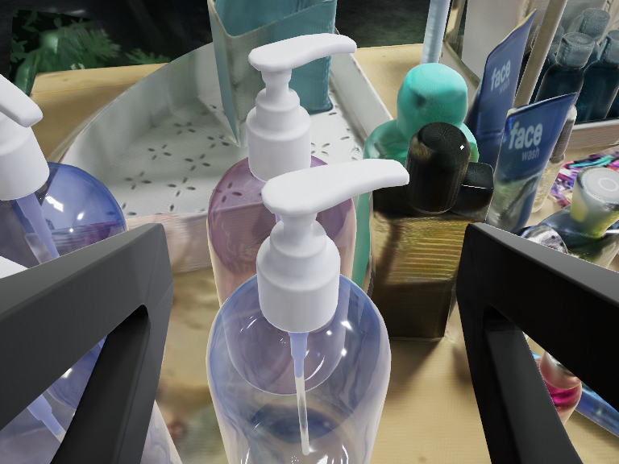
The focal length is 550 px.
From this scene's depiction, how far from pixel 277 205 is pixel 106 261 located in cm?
8.2

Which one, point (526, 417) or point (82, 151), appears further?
point (82, 151)

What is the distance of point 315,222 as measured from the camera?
16.8 cm

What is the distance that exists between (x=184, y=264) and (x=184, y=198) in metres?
0.062

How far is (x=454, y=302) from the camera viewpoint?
1.062 ft

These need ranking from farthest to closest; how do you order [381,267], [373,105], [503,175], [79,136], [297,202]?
[373,105]
[79,136]
[503,175]
[381,267]
[297,202]

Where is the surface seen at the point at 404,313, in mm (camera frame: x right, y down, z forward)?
(57, 49, 331)

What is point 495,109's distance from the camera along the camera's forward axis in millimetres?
366

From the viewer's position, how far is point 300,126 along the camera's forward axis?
218mm

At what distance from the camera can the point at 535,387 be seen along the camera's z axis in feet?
0.252

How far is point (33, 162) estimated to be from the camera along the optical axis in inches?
8.63

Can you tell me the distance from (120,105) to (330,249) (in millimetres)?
331

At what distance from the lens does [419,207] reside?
266 millimetres

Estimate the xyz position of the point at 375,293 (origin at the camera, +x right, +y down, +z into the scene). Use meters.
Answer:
(0.038, 0.036, 0.320)

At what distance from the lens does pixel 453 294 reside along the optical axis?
0.317 m

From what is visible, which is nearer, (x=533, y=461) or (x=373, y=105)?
(x=533, y=461)

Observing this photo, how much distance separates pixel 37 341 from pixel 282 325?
130 millimetres
